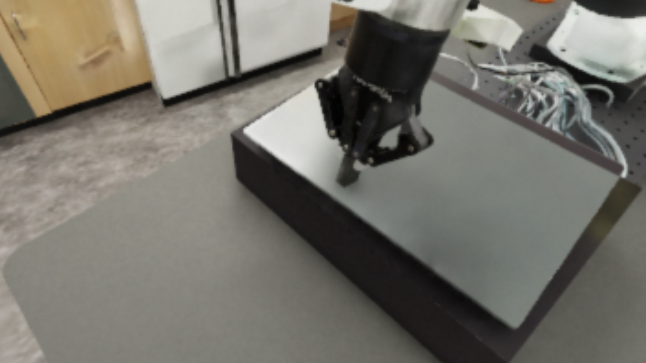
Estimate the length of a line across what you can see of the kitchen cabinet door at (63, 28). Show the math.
True span ~ 44.8 cm
Edges: (16, 42), (133, 8)
Span in pixels = sqrt((133 - 16)**2 + (42 - 8)**2) = 122 px
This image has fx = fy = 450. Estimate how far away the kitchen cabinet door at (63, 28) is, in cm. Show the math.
Depth = focal length * true span / span in pixels = 450 * 44.8 / 122 = 165.2 cm
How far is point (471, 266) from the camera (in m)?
0.41
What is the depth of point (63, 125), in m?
2.06
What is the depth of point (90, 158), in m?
1.93
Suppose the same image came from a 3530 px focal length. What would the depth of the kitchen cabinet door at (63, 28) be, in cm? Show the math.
Depth = focal length * true span / span in pixels = 3530 * 44.8 / 122 = 1296.3 cm
